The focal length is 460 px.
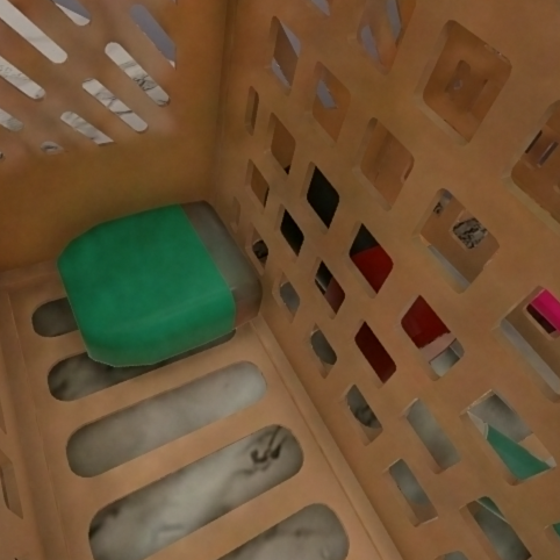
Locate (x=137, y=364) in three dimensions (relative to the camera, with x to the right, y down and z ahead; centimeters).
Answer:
(-4.3, 2.5, 13.8)

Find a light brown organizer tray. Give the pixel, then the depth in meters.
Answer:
[13,222], 0.137 meters

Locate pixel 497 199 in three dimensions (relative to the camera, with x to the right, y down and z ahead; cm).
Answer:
(3.1, -1.2, 6.6)

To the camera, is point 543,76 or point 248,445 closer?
point 543,76

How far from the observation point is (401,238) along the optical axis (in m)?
0.086

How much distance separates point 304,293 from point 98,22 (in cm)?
8.5

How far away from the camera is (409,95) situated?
7.4 centimetres

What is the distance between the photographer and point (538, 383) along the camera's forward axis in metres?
0.071

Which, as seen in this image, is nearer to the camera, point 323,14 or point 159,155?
point 323,14

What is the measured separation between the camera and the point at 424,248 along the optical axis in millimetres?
84

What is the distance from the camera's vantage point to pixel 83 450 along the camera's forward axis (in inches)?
5.17

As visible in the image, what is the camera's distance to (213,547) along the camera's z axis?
0.392 ft

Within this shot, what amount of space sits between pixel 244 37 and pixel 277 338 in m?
0.092

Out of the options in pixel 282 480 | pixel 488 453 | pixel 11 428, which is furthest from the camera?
pixel 282 480

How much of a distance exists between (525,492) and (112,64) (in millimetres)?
129

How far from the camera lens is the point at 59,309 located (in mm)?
156

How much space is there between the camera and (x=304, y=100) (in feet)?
0.327

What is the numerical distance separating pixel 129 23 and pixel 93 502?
121 millimetres
